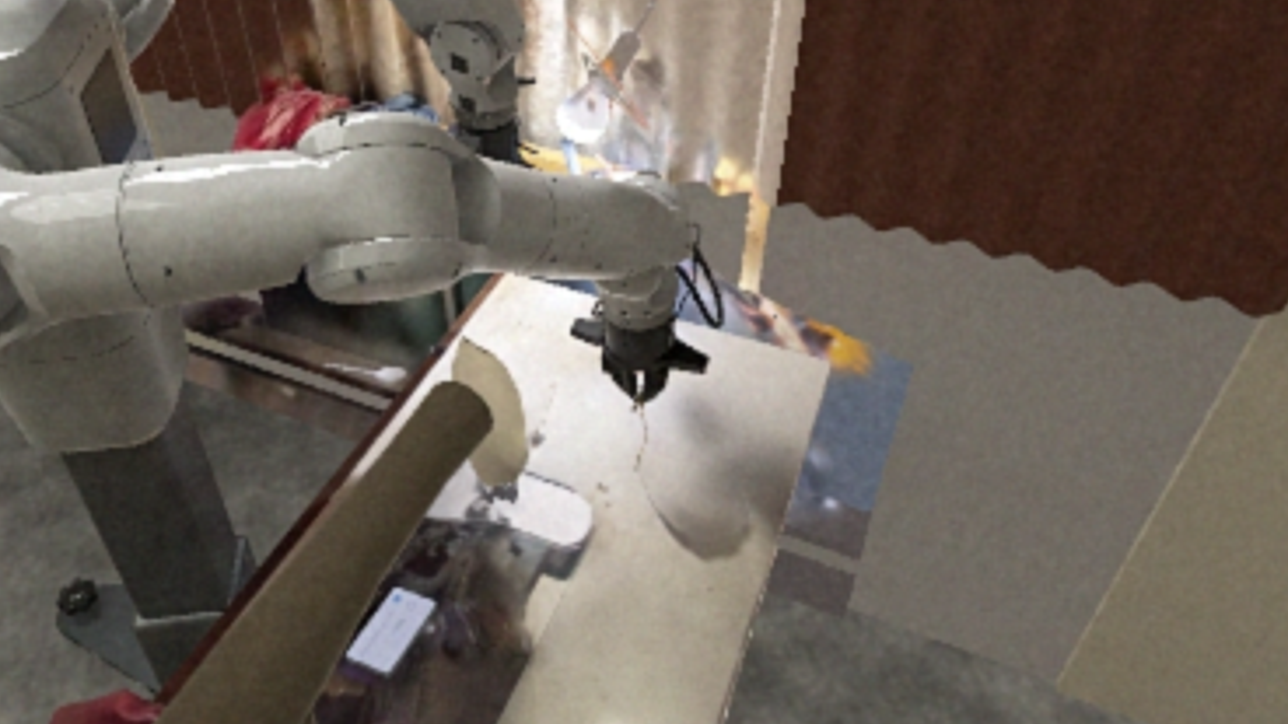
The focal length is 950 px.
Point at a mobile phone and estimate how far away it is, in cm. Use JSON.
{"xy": [393, 613], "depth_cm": 94.9}
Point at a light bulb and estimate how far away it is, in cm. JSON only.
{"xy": [589, 120], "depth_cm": 117.8}
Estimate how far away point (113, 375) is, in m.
0.826
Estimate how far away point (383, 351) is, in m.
1.718
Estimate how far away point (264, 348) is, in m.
1.776
